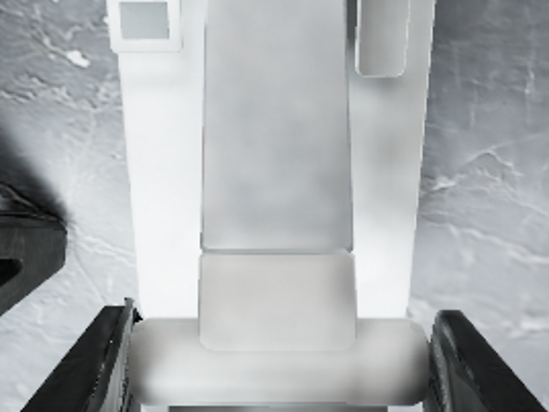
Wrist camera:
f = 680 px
The distance from the camera to the point at [60, 368] comes out to 0.086 metres.
The distance from the camera to the point at [447, 337] comes out to 0.097 metres.
The distance from the camera to the point at [178, 135] comes out to 0.147 metres.
The distance from the camera to the point at [7, 207] comes out to 0.202 metres.
The distance from the camera to the point at [164, 182] comes out to 0.152 metres.
The distance from the camera to the point at [384, 129] comes out to 0.147 metres.
The distance from the camera to the point at [419, 129] is 0.147 metres.
